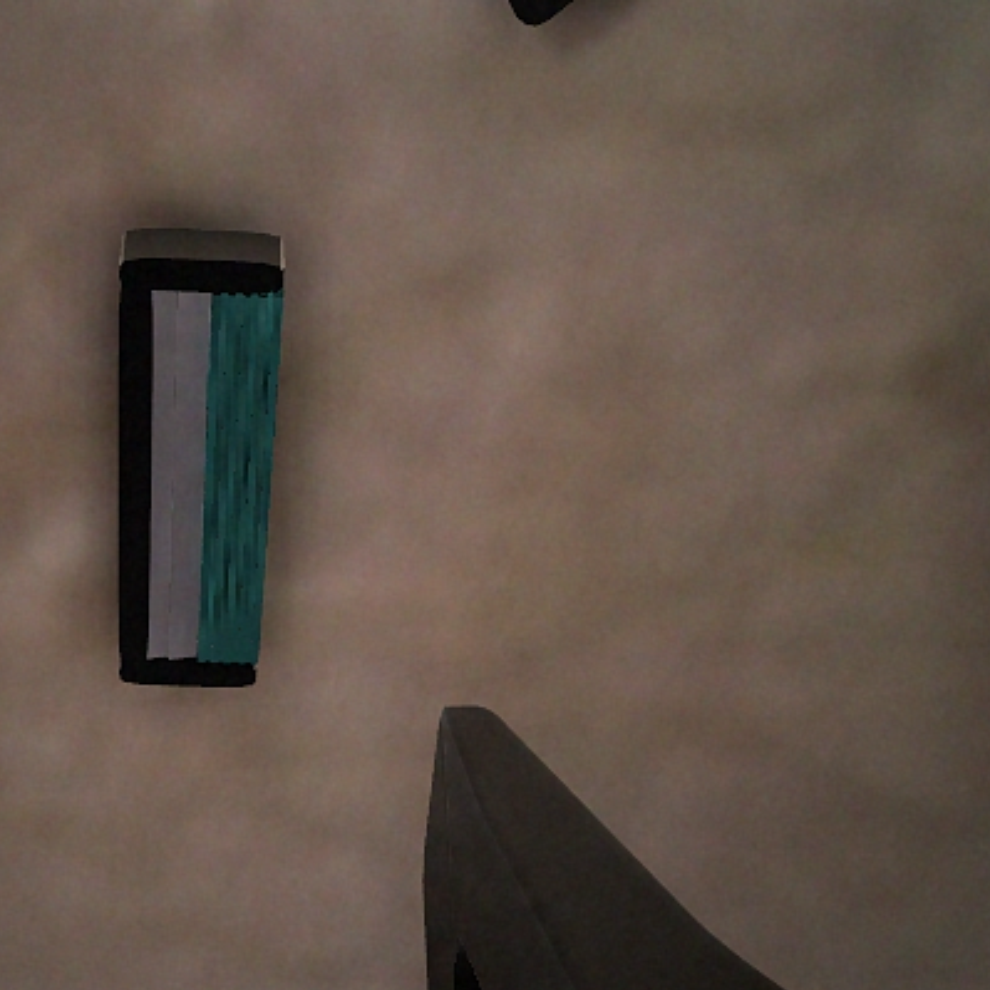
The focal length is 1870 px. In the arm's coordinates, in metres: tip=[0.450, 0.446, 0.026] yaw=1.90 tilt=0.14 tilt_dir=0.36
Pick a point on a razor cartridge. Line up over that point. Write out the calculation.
Razor cartridge: at (204, 636)
Spot straight below the gripper: (203, 497)
Offset right in the image: about 0.001 m
Offset up in the image: about -0.014 m
Image right, in the arm's axes = (cos(yaw), sin(yaw)) = (cos(1.90), sin(1.90)) = (-0.323, 0.946)
Image up, in the arm's axes = (-sin(yaw), cos(yaw)) = (-0.946, -0.323)
Move = offset right * image right + offset up * image up = 0.001 * (-0.323, 0.946) + (-0.014) * (-0.946, -0.323) = (0.013, 0.005) m
Goal = tip + move = (0.450, 0.446) + (0.013, 0.005) = (0.463, 0.451) m
Distance to move = sqrt(0.013^2 + 0.005^2) = 0.014 m
Lined up already (within 0.02 m)? 0.014 < 0.02, so yes
